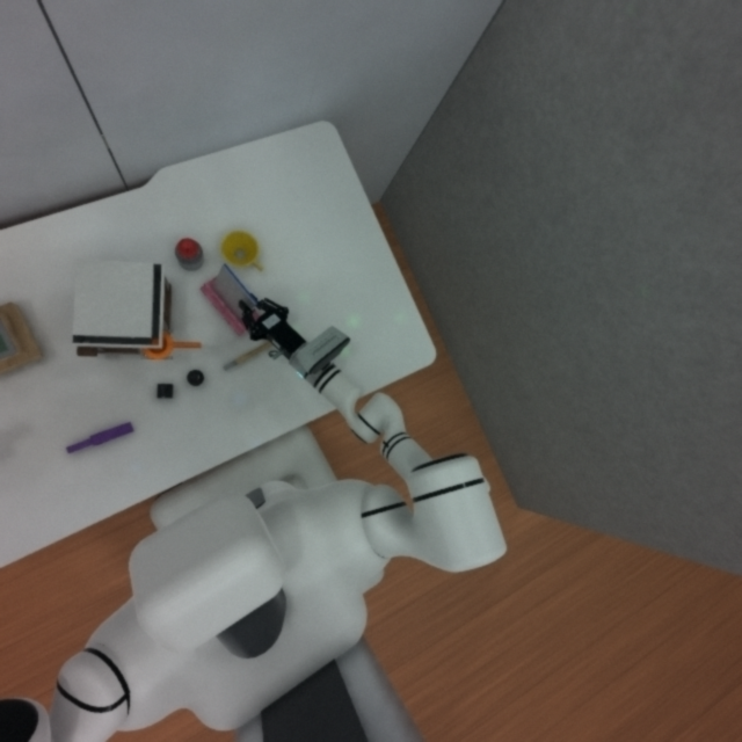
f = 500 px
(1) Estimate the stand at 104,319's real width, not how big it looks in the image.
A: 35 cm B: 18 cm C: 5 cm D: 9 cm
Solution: B
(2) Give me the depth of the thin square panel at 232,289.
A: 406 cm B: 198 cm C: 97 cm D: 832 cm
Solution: C
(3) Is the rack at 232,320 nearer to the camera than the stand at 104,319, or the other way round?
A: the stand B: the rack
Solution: A
